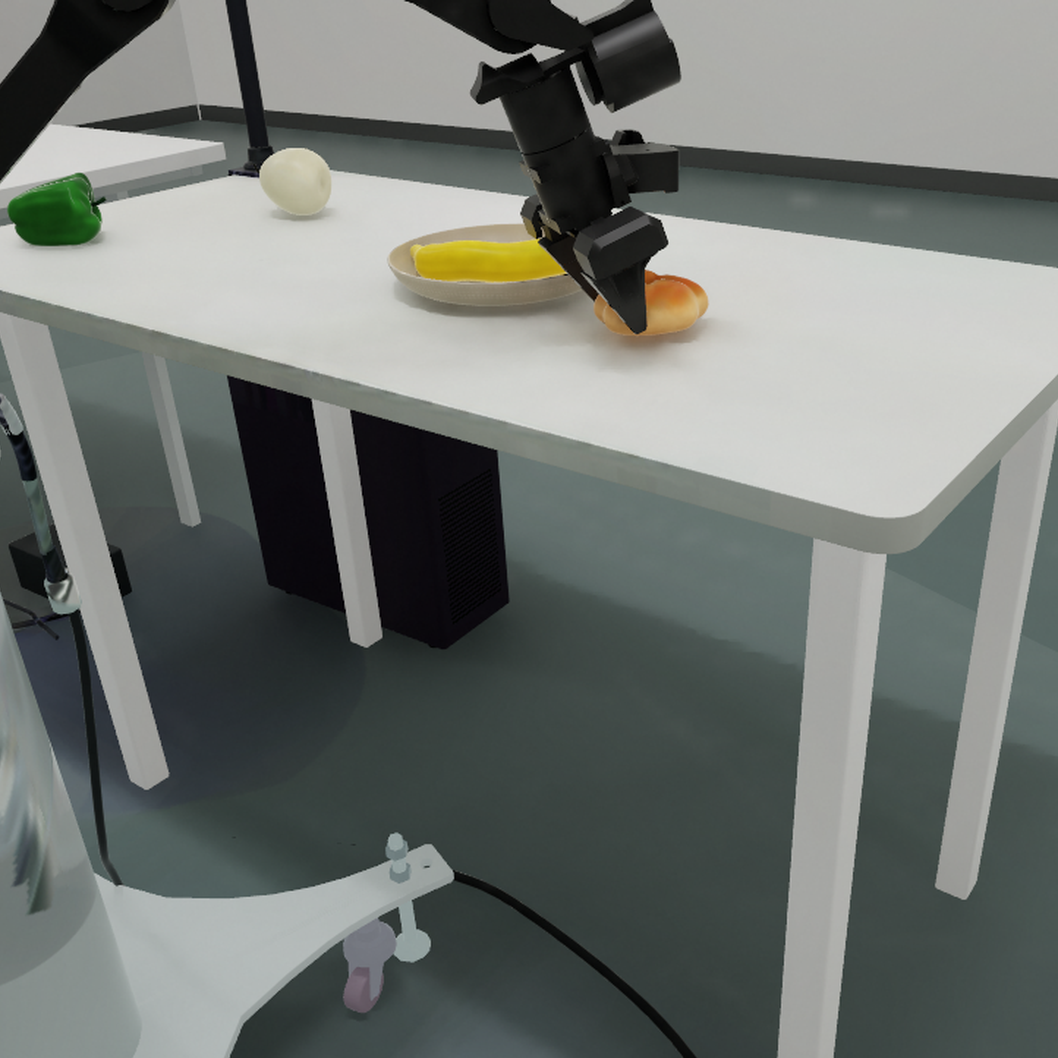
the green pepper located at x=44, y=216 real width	0.3 feet
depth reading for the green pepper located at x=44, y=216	4.1 feet
